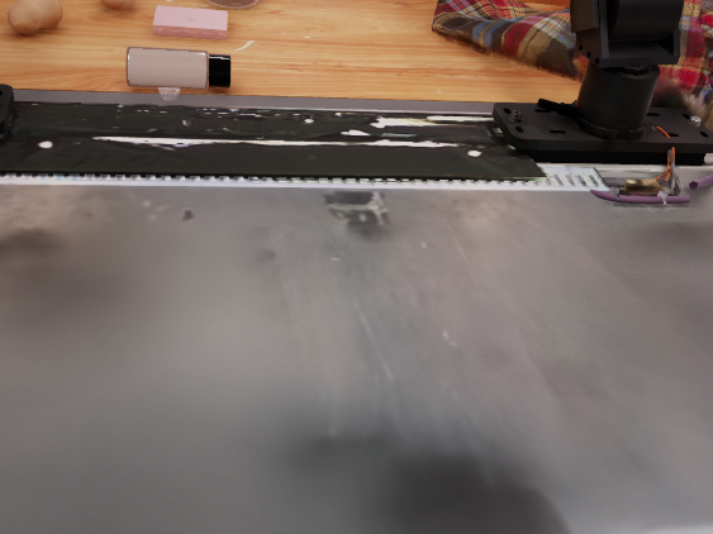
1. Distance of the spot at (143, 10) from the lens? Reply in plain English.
From where the picture was taken, the spot at (143, 10) is about 37.9 in away.
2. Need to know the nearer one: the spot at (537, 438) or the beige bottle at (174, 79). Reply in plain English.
Of the spot at (537, 438) and the beige bottle at (174, 79), the camera is closer to the spot at (537, 438).
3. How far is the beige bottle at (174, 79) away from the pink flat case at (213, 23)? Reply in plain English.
The distance of the beige bottle at (174, 79) from the pink flat case at (213, 23) is about 5.8 in.
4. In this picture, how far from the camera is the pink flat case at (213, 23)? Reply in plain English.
The image puts the pink flat case at (213, 23) at a depth of 36.5 in.
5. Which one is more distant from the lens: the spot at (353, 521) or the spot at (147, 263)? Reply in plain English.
In this photo, of the spot at (353, 521) and the spot at (147, 263), the more distant one is the spot at (147, 263).
